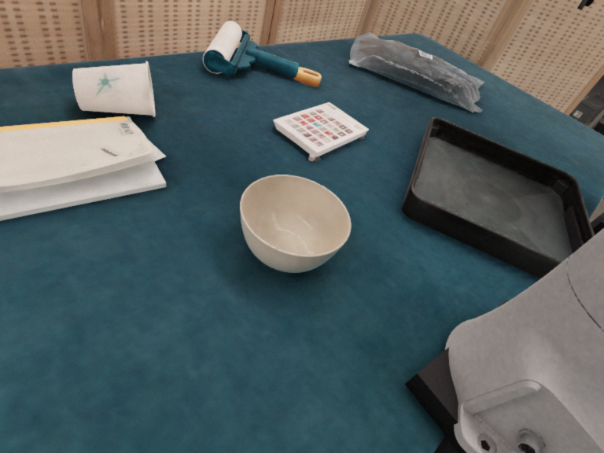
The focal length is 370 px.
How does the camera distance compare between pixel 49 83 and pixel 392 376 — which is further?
pixel 49 83

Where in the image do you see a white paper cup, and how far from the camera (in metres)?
(118, 97), 0.483 metres

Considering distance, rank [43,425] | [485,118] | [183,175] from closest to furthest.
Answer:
[43,425] < [183,175] < [485,118]

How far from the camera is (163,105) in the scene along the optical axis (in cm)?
56.2

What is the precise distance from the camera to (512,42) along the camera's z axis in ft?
3.749

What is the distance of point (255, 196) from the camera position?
0.408 m

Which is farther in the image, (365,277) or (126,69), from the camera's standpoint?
(126,69)

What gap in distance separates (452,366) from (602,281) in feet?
0.500

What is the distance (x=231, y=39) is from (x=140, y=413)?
0.651 metres

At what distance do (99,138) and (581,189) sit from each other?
2.786 ft

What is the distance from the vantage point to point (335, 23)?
1.327 m

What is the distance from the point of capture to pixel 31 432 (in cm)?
25.4

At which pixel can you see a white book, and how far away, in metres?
[39, 182], 0.381 metres

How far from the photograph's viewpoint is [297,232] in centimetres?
43.8

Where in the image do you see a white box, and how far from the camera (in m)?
[314, 127], 0.600 m

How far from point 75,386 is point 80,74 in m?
0.385

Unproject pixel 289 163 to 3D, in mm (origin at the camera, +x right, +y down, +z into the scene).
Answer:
(-19, -92, 542)

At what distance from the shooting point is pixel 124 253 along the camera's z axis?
369 millimetres

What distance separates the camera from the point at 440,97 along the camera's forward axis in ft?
2.793

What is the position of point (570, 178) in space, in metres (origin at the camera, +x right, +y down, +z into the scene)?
(0.486, -0.086, 0.667)

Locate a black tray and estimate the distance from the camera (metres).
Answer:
(459, 163), 0.670 metres

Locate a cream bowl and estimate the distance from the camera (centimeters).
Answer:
(307, 228), 43.9 centimeters

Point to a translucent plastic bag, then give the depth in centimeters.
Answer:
[418, 77], 84.1 centimeters
